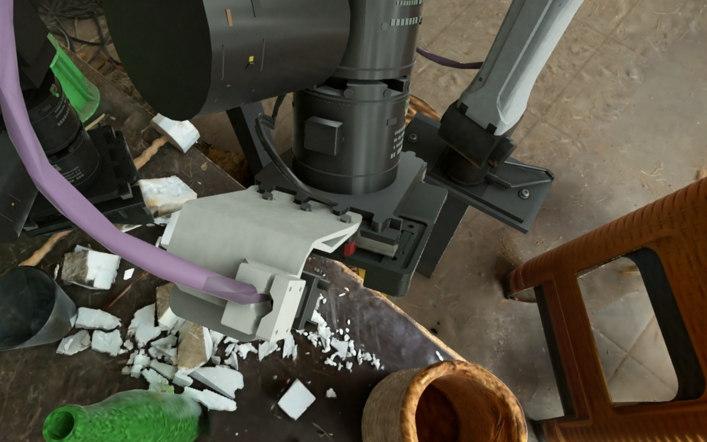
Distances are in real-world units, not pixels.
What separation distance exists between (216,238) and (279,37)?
0.255 ft

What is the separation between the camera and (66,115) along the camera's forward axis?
1.077 feet

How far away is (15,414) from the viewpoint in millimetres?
511

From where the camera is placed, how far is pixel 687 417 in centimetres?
54.1

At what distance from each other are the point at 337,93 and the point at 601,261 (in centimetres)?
64.6

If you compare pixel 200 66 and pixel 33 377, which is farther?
pixel 33 377

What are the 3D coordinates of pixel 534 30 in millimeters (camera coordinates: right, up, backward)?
(159, 168, -386)

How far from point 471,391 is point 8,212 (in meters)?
0.344

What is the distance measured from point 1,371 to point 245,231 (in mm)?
558

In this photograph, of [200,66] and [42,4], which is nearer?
[200,66]

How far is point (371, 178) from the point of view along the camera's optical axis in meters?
0.215

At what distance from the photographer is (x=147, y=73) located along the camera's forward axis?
14.1 cm

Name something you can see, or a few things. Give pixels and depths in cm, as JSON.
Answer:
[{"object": "broken block", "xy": [77, 269], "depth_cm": 54.9}]

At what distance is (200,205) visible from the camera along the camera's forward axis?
174 millimetres

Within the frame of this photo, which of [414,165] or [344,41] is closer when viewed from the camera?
[344,41]

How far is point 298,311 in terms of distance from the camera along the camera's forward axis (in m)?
0.166

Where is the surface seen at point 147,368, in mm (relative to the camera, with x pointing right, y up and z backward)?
(-248, -178, -531)

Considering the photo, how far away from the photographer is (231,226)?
16.8 cm
